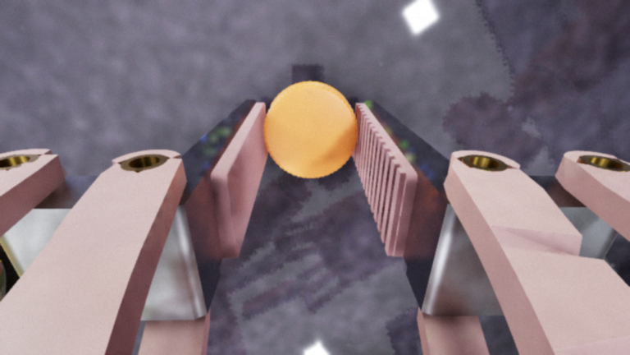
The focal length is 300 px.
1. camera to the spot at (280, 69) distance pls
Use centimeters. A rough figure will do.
12 centimetres
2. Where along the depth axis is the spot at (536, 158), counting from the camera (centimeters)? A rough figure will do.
13 centimetres
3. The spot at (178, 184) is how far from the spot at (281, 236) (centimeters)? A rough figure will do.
10 centimetres
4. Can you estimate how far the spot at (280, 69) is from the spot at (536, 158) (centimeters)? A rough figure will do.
12 centimetres
